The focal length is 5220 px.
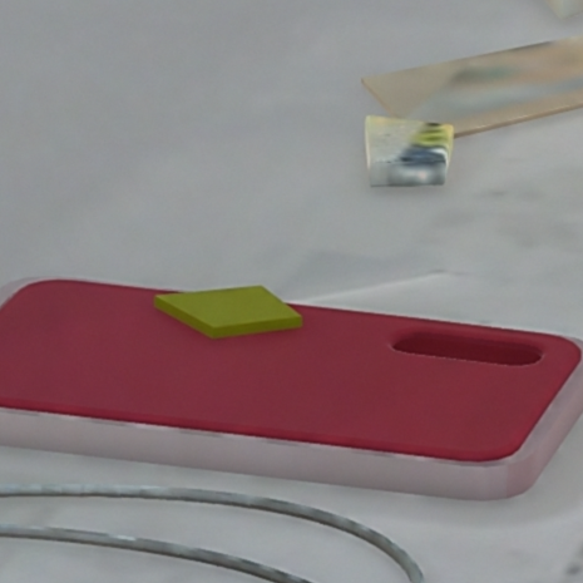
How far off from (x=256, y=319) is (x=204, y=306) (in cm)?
1.4

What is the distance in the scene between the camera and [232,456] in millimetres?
1142

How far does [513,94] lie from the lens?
1.398 meters

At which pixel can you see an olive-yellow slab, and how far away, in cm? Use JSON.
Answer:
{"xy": [186, 307], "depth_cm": 120.5}

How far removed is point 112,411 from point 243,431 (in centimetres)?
3.0

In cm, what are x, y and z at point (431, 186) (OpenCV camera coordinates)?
(3.6, -2.7, 133.0)

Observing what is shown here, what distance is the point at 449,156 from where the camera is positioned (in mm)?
1343

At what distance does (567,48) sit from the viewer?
1439mm

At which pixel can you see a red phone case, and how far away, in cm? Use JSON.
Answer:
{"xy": [124, 359], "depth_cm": 118.1}

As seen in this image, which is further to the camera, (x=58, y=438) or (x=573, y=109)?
(x=573, y=109)

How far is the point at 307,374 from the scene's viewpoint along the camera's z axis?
3.852 ft

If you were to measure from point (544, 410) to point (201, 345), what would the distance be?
84mm

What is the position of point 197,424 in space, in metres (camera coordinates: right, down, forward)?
(-0.021, 0.029, 1.145)

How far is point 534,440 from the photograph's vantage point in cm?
114.4

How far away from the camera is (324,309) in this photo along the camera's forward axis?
3.985 feet

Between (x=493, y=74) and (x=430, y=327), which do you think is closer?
(x=430, y=327)

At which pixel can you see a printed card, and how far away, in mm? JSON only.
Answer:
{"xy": [482, 85], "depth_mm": 1405}

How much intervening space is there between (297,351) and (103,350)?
0.145ft

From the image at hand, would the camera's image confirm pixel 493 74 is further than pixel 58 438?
Yes

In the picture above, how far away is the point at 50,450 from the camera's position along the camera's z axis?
1.153 meters
